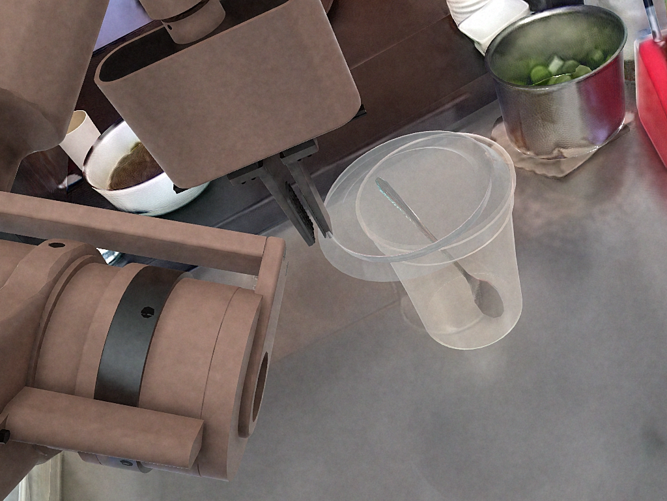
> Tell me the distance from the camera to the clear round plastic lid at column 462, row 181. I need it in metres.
About 0.550 metres
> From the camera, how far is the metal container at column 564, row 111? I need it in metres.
About 0.785 metres
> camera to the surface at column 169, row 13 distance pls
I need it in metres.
About 0.420 metres
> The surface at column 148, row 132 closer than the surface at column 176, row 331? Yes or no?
No
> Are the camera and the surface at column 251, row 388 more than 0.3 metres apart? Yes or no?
No
